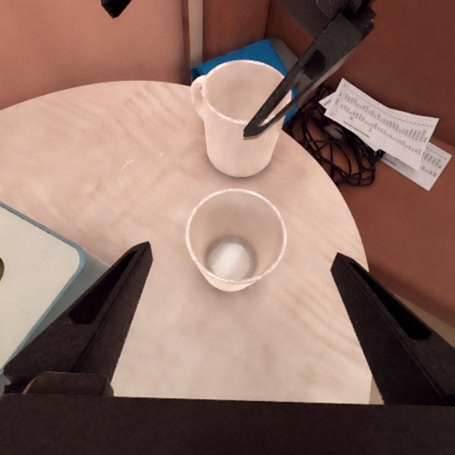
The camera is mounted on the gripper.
the white cup without handle @ (229, 249) lateral displacement from the gripper axis: left: 7 mm
forward reach from the gripper tips to the white cup without handle @ (229, 249): 106 mm
the spot at (364, 265) offset from the gripper tips along pointing direction: 102 mm
the spot at (300, 62) horizontal side vs hand: right
the spot at (300, 62) depth along approach from the fingertips: 43 mm
range to the spot at (16, 117) from gripper tips: 406 mm
the spot at (364, 265) left-right relation to gripper: right
